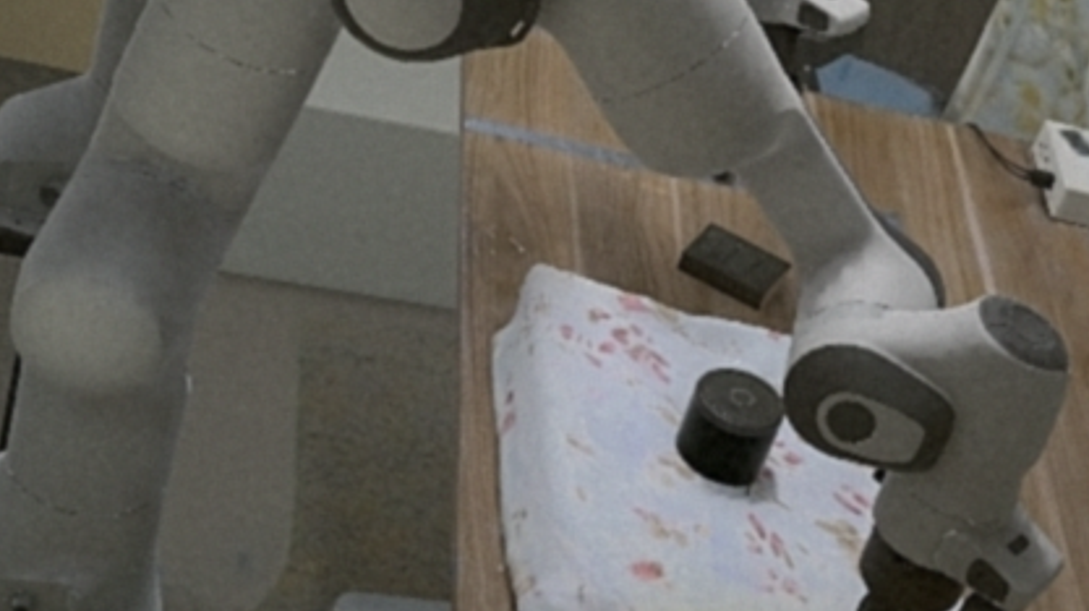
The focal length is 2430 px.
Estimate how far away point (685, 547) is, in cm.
195.8
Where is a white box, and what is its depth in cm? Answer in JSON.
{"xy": [1079, 160], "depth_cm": 274.7}
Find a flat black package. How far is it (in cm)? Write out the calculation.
Location: (724, 262)
Edge pixels: (689, 243), (777, 289)
Apparent size = √((777 - 689)² + (289 - 243)²) = 99 px
Actual size ≈ 9.8 cm
Distance from the camera = focal length × actual size / apparent size = 2430 × 9.8 / 99 = 240.5 cm
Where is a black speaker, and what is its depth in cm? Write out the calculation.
Location: (727, 455)
Edge pixels: (708, 479), (750, 373)
Apparent size = √((750 - 708)² + (479 - 373)²) = 114 px
Actual size ≈ 9.8 cm
Distance from the camera = focal length × actual size / apparent size = 2430 × 9.8 / 114 = 208.9 cm
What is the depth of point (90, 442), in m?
1.603
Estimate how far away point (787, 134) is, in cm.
153.0
